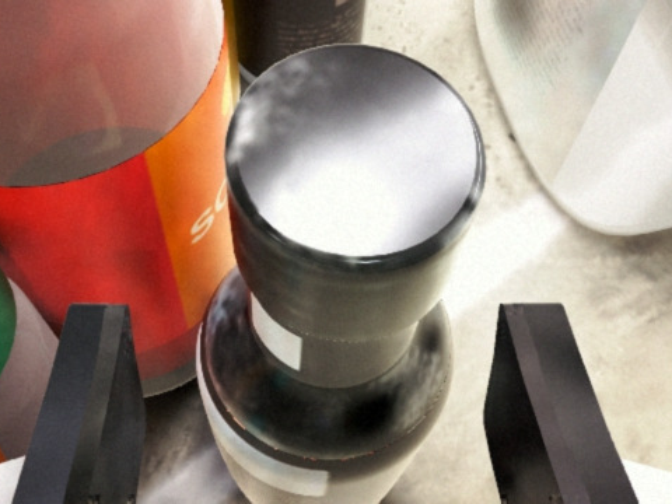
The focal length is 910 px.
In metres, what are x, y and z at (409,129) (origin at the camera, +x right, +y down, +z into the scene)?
(0.009, -0.015, 0.114)

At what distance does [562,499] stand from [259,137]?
5.5 cm

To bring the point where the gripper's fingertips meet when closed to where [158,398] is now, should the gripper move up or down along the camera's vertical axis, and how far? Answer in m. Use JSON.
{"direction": "down", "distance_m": 0.030}

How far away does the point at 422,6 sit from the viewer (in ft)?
1.059

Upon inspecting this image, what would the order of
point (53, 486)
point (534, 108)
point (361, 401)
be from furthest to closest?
point (534, 108) > point (361, 401) > point (53, 486)

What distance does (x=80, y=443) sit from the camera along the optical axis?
0.091m

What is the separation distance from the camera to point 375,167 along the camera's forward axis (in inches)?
4.38

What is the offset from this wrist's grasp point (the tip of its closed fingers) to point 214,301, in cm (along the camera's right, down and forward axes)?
(-2.1, -0.3, 5.4)

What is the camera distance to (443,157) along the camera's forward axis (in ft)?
0.369

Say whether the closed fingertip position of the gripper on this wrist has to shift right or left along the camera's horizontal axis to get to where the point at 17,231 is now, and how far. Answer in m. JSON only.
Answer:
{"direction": "left", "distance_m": 0.054}

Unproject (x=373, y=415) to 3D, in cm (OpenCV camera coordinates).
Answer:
(0.7, 2.9, 16.0)

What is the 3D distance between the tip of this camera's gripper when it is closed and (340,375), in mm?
28

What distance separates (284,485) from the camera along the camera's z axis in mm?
180

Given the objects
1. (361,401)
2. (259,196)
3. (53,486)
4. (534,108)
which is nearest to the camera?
(53,486)

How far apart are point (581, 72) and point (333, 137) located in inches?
5.69

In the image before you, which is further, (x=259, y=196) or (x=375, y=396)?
(x=375, y=396)

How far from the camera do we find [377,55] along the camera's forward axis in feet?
0.389

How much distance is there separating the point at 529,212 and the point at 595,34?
75 millimetres

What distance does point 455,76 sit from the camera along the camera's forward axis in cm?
31.0

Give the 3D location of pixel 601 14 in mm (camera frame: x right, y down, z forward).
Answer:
(64, -57, 222)

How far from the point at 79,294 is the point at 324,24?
0.121 meters

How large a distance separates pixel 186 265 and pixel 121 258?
0.022 meters

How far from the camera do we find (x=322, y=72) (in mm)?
117

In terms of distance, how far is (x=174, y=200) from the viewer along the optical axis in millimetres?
170

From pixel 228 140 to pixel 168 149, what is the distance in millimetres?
46

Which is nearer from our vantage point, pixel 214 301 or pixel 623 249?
pixel 214 301
